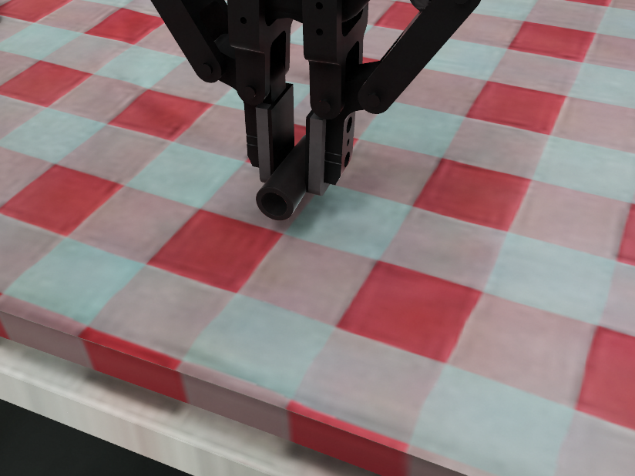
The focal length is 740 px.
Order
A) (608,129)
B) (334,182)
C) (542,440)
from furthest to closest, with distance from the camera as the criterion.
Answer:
(608,129) > (334,182) > (542,440)

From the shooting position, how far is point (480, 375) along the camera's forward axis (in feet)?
0.826

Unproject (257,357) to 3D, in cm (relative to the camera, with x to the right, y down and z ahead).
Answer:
(-2.1, 4.1, 25.6)

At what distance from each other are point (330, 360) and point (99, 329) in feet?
0.278

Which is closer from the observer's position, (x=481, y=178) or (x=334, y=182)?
(x=334, y=182)

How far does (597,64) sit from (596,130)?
0.071 metres

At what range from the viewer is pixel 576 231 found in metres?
0.311

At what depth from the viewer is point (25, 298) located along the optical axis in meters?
0.275

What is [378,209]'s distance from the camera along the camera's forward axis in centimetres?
32.1

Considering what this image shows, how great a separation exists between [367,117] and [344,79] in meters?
0.112

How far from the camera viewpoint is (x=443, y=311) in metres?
0.274

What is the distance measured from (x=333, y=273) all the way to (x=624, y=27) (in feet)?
0.913

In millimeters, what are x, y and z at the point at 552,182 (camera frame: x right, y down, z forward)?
(102, -24, 337)

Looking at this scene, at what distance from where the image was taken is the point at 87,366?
0.911 feet

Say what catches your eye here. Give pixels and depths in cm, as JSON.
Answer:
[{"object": "black marker cap", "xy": [271, 195], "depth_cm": 30.2}]

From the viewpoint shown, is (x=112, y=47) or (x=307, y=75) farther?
(x=112, y=47)

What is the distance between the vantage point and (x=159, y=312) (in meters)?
0.271

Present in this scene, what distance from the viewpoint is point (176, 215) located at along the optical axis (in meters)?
0.316
